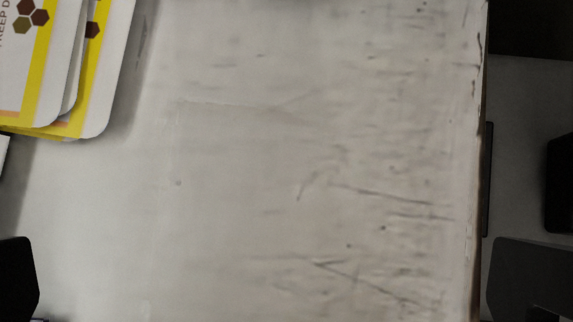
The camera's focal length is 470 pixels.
Query: Let me know the depth of the point at (x=131, y=294).
Result: 247 mm, roughly.
Query: Let me know the depth of the point at (x=528, y=309).
Result: 78 mm, roughly.
Query: Let me know the depth of the point at (x=425, y=50).
Result: 260 mm, roughly.
Query: Let me know the depth of the point at (x=333, y=237).
Result: 247 mm, roughly.
Query: Let me know the depth of the point at (x=386, y=4).
Result: 265 mm, roughly.
Query: Let me know the depth of the point at (x=56, y=41).
Result: 248 mm, roughly.
